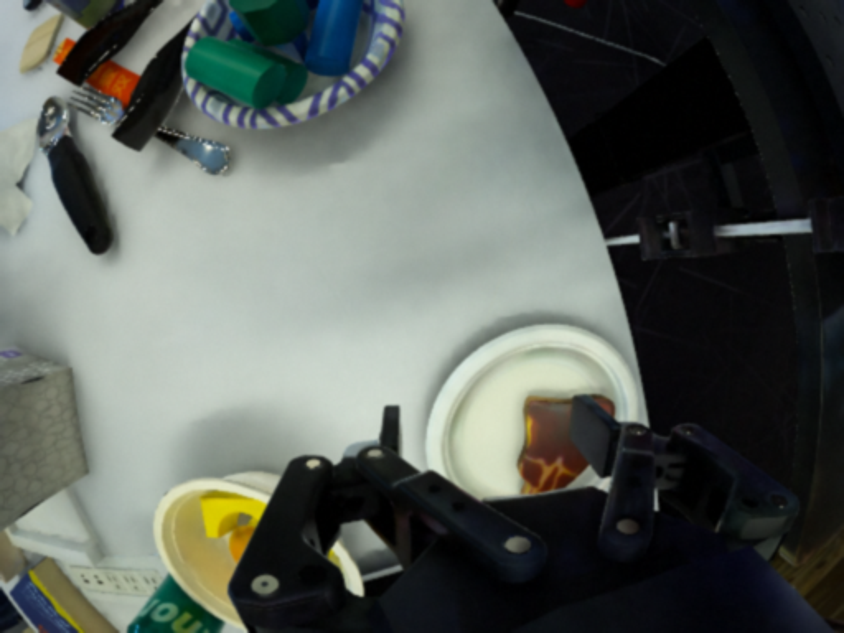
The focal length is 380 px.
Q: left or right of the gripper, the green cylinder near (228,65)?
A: Left
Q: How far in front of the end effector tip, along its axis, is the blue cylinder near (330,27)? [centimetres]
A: 6.1cm
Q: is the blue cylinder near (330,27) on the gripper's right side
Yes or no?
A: No
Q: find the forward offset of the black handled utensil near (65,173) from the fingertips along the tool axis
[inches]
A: 2.5in
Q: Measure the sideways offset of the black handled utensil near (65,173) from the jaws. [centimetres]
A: Left: 30.7cm
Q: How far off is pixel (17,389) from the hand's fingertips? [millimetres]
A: 337mm
